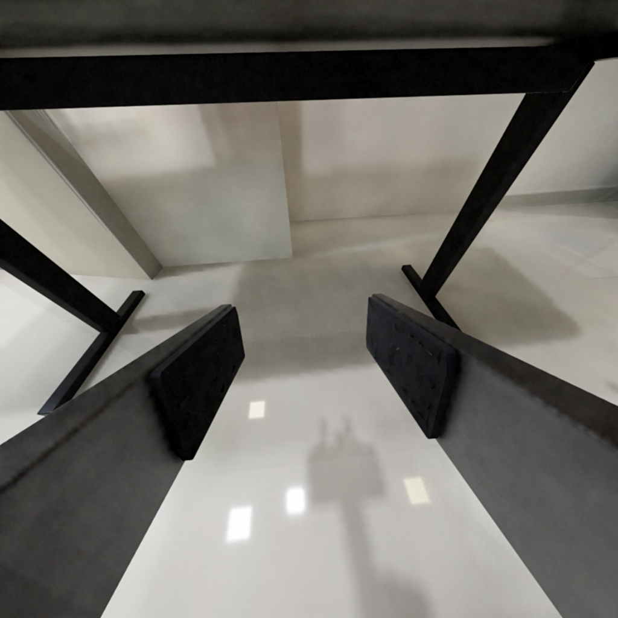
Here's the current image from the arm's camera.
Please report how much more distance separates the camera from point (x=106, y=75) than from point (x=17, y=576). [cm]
Depth difference is 31.9 centimeters.
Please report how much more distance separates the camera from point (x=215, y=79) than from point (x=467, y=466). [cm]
Depth difference is 31.6 centimeters.
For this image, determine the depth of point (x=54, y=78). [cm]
Somewhere near 33.4 centimeters.
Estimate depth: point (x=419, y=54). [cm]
Roughly 35.2 centimeters.
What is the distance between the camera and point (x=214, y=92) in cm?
Looks like 36.3 centimeters.
